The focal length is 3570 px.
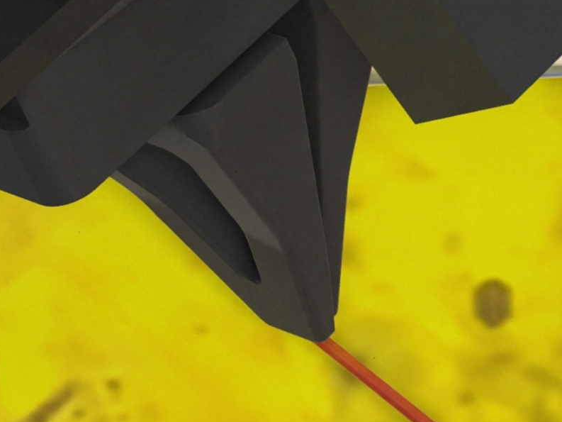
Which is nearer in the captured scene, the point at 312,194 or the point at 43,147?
the point at 43,147

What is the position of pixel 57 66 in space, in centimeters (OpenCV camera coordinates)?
(-3.1, -2.0, 49.6)

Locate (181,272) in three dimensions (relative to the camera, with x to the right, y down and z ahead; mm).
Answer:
(-17, 11, 627)

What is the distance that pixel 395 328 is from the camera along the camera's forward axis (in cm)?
62.1

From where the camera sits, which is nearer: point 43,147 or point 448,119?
point 43,147

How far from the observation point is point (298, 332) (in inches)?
22.98

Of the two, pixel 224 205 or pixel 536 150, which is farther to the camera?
pixel 536 150

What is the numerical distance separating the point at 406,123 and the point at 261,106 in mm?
127

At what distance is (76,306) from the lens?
0.622 meters

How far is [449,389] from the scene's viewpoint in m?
0.614

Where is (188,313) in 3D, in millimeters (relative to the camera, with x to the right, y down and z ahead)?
(-16, 18, 622)

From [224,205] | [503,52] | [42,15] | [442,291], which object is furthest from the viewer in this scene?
[442,291]

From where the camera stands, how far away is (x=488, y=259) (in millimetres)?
631

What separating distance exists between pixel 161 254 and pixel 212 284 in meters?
0.011

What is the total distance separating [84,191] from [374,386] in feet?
0.308

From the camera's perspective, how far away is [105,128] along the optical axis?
50.6cm

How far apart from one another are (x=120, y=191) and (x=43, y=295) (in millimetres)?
26

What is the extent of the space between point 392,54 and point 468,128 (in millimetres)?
182

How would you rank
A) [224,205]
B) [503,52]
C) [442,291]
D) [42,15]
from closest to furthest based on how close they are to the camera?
[503,52]
[42,15]
[224,205]
[442,291]

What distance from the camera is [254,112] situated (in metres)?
0.522

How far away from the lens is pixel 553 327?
24.52 inches

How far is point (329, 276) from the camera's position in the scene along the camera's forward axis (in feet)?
1.871

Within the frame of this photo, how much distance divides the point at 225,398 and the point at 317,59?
95 mm
